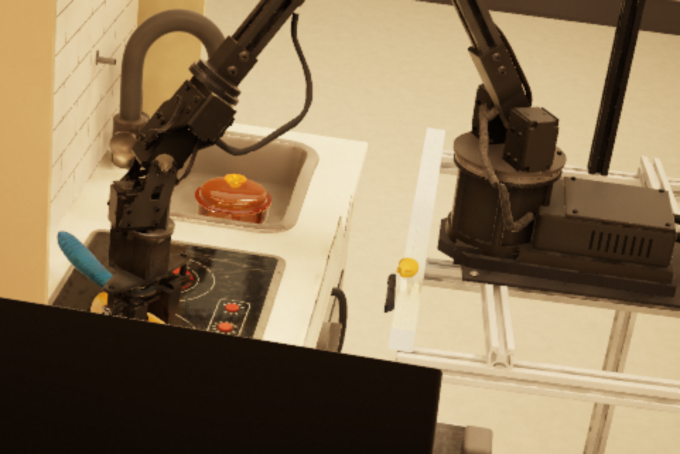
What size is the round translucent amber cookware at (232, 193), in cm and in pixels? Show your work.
Actual span ≈ 8.1 cm
Endpoints: (195, 193), (268, 193)
Span in the image = 268 - 195 = 73 px
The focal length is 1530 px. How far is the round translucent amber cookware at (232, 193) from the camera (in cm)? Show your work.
Depth = focal length * actual span / span in the image = 1530 * 8.1 / 73 = 169.8 cm
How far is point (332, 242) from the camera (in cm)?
147.6
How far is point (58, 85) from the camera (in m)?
1.44
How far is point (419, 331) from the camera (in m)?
2.78
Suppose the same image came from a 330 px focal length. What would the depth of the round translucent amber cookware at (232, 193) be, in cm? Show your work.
Depth = focal length * actual span / span in the image = 330 * 8.1 / 73 = 36.6 cm
